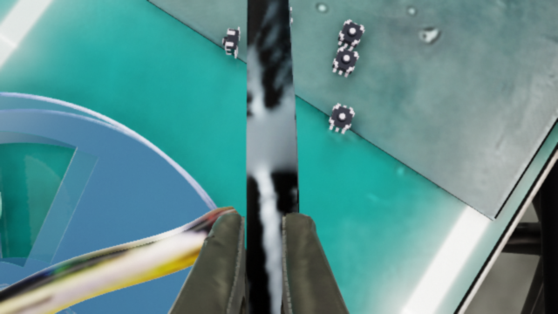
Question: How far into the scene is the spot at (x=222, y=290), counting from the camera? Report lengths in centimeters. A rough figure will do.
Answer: About 8 centimeters from the camera.

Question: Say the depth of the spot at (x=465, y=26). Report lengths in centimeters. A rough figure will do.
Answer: 22 centimeters or so.

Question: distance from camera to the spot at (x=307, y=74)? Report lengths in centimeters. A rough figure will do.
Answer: Maybe 21 centimeters.

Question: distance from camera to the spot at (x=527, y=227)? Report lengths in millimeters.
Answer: Depth: 882 millimeters.

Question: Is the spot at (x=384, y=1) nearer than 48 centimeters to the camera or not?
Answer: yes

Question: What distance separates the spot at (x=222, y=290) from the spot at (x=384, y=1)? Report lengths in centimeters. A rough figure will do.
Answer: About 17 centimeters.

